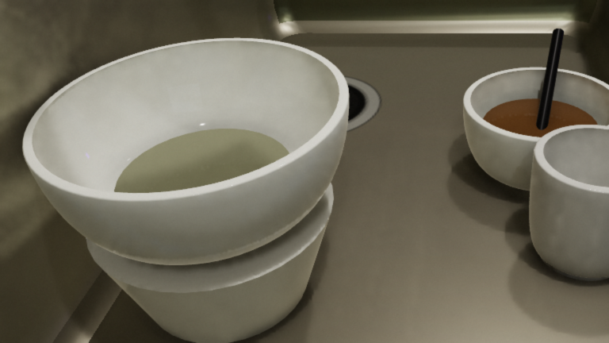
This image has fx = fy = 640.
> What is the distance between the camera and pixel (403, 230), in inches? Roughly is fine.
17in
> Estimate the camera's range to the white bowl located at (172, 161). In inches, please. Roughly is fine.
15in
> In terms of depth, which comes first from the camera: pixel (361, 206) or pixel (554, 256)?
Pixel (554, 256)
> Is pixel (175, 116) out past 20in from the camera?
Nope
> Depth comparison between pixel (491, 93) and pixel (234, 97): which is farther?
Pixel (491, 93)
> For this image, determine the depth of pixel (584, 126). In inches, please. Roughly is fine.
15in
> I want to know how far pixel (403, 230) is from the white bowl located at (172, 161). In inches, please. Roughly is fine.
6in
